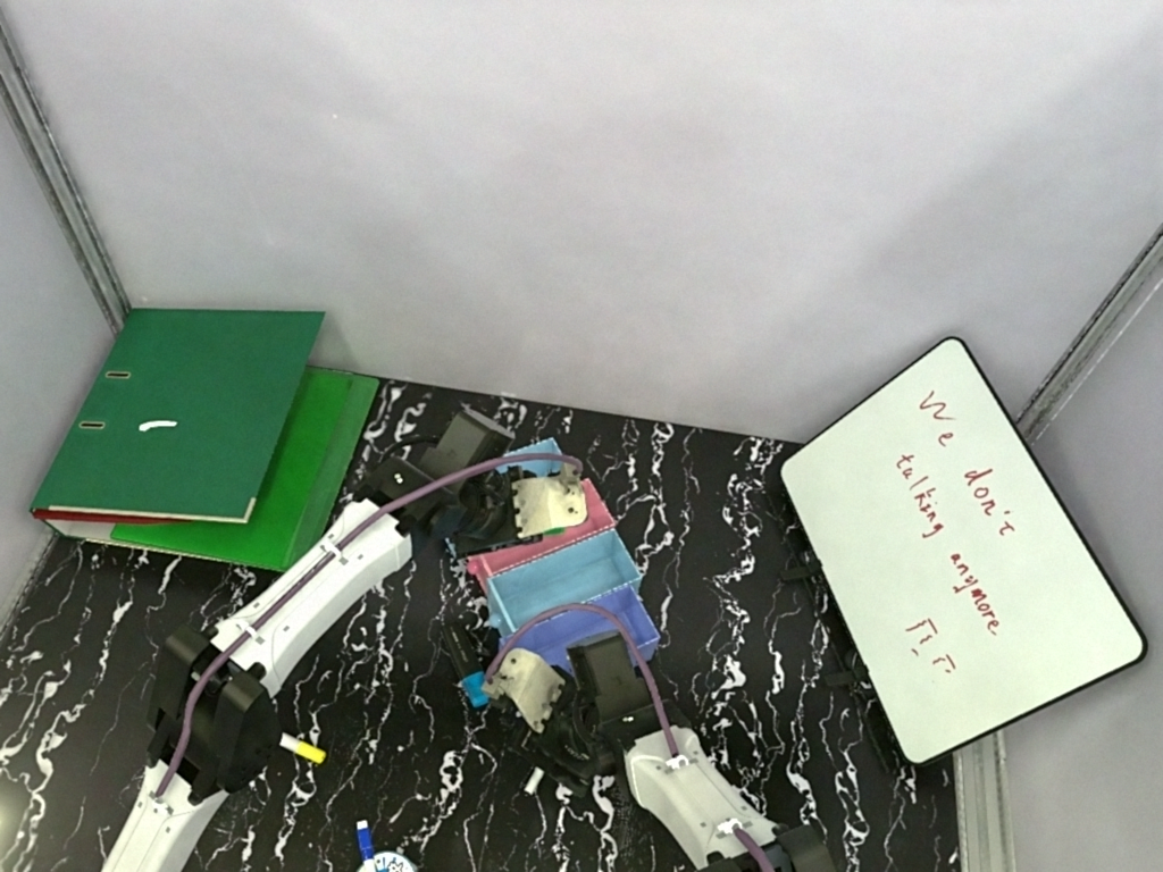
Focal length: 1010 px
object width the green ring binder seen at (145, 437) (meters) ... 0.34
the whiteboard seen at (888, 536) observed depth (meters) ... 1.21
